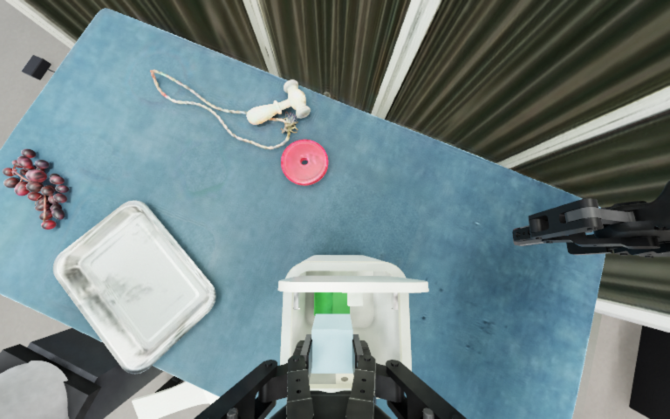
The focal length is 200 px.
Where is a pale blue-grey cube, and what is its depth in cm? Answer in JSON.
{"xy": [334, 357], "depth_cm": 17.5}
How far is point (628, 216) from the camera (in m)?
0.166
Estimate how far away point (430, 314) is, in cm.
38.8
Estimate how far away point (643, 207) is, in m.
0.158
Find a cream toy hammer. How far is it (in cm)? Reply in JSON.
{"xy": [258, 116], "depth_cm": 40.9}
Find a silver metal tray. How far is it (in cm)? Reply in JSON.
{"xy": [142, 297], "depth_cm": 37.9}
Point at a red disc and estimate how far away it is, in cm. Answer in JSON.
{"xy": [320, 161], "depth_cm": 41.4}
